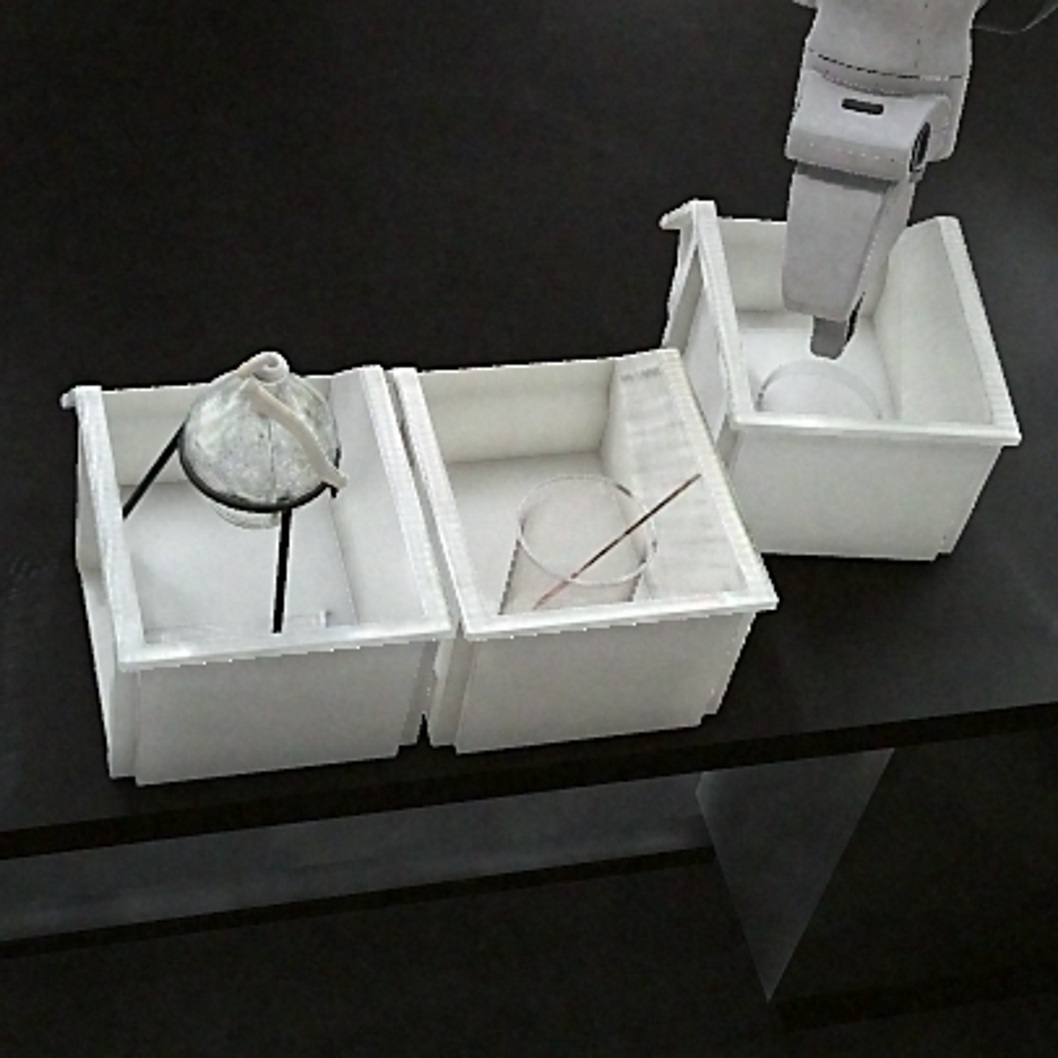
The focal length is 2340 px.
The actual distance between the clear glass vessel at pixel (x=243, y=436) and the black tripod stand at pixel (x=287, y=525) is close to 5.3 cm.
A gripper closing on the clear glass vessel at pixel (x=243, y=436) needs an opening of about 7.3 cm.
